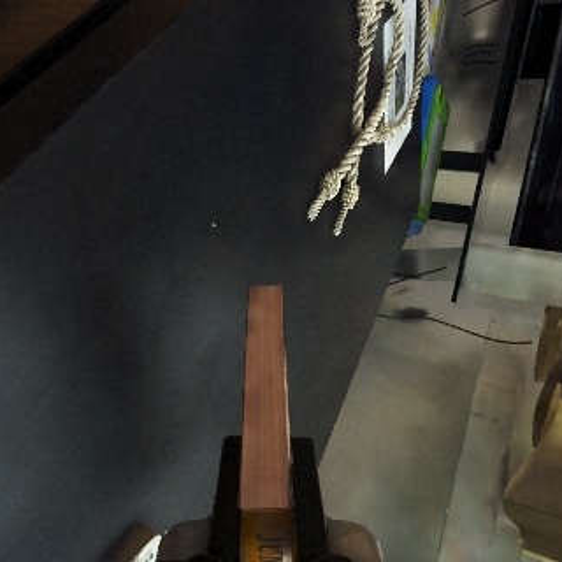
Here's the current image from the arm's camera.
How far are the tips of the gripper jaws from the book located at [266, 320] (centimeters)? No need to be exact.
5
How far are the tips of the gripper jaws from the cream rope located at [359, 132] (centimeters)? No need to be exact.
37
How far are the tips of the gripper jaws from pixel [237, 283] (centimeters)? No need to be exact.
18
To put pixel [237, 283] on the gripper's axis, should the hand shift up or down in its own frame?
down
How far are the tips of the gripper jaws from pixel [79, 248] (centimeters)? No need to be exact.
12
